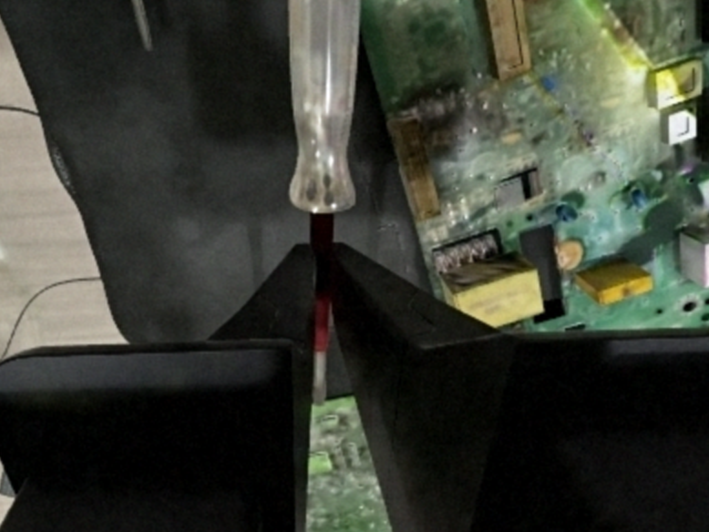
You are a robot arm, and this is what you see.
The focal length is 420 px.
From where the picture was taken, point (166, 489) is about 0.040 m away.
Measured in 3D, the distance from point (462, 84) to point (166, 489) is 0.133 m.
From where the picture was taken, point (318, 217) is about 0.097 m away.
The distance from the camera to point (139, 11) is 0.098 m.
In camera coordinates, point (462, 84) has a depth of 0.135 m.
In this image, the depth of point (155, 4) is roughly 0.106 m.
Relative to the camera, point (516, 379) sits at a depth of 0.042 m.
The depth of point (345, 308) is 0.092 m.
